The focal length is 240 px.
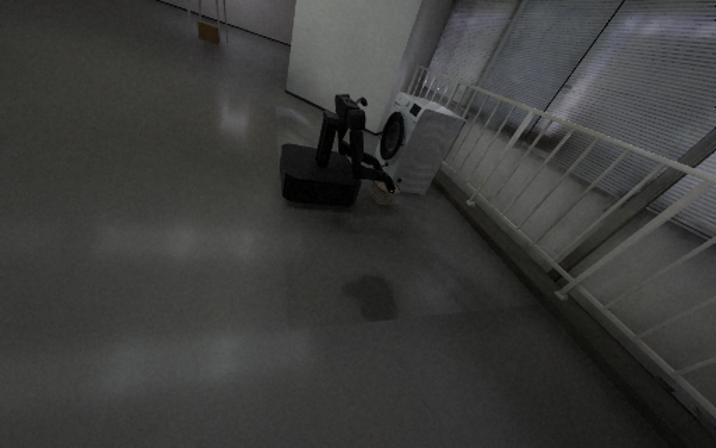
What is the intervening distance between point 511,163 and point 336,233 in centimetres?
208.8

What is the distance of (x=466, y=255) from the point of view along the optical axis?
2.066 m

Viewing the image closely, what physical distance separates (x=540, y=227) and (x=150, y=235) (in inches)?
117.51

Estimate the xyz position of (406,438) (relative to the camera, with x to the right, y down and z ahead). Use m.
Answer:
(0.188, 0.836, 0.939)

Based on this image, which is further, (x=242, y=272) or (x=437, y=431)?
(x=242, y=272)

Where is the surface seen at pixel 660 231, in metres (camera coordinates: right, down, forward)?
(1.989, 0.051, 1.583)

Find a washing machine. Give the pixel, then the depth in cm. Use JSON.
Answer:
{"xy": [410, 157], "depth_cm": 236.3}

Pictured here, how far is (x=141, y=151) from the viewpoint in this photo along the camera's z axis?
1.825m

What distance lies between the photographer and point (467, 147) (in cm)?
313.1

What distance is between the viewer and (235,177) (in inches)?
76.26

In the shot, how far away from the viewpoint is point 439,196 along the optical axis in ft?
9.432

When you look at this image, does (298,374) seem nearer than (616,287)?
Yes

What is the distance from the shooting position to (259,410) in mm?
872

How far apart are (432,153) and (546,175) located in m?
1.051

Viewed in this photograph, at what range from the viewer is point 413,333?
1.311 m

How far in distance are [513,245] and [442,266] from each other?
0.958 metres

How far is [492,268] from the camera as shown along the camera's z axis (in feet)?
6.691

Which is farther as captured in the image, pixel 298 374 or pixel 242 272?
pixel 242 272
